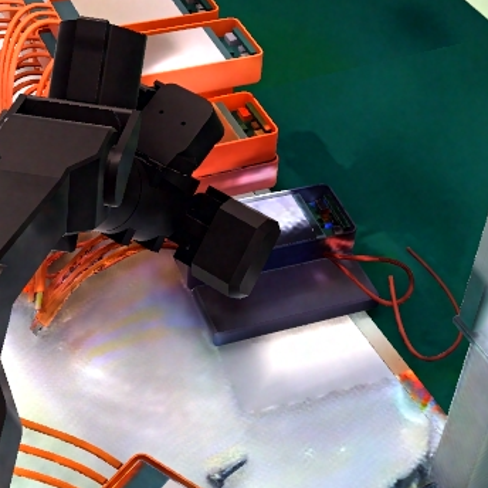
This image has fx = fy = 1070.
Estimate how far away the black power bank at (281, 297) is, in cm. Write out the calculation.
True size ≈ 13.0 cm
Edges: (201, 317), (352, 280)
Apparent size = sqrt((352 - 201)^2 + (317 - 280)^2) = 155 px
Depth = focal length * true size / apparent size = 1070 * 13.0 / 155 = 89.7 cm
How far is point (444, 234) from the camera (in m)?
0.961
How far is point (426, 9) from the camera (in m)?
1.254
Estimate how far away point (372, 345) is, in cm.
84.9
